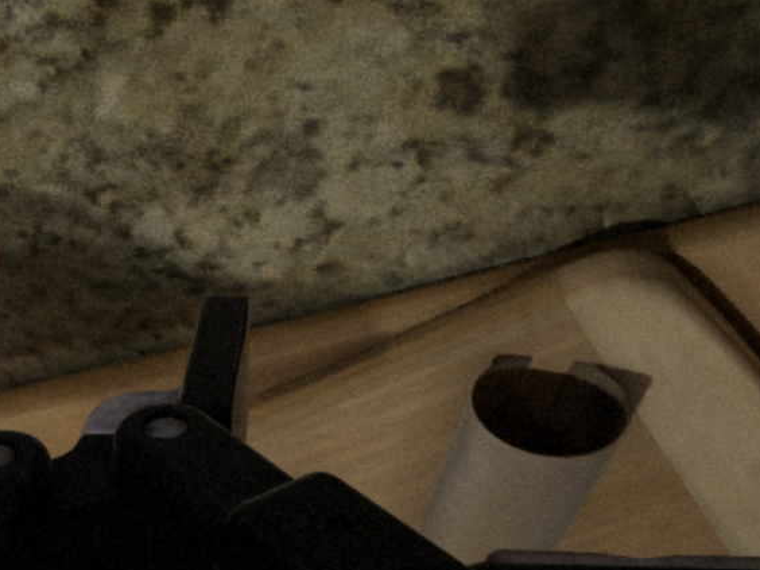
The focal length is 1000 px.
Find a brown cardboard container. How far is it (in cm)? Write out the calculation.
Pixel: (480, 500)
Edges: (458, 423), (586, 499)
Apparent size = sqrt((586 - 458)^2 + (499 - 423)^2) = 149 px
True size: about 4.5 cm
Depth = focal length * true size / apparent size = 1000 * 4.5 / 149 = 30.2 cm
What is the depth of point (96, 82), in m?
0.271
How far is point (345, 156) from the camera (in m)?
0.287
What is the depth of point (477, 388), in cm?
28.9
